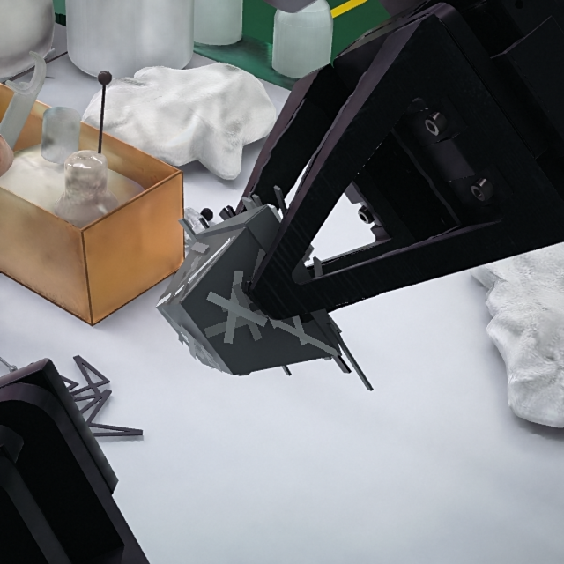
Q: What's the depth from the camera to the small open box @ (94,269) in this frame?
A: 23.2 inches.
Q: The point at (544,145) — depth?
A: 14.4 inches.
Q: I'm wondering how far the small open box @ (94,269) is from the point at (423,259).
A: 9.9 inches.
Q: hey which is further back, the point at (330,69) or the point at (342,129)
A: The point at (330,69).
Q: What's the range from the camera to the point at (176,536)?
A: 19.7 inches.
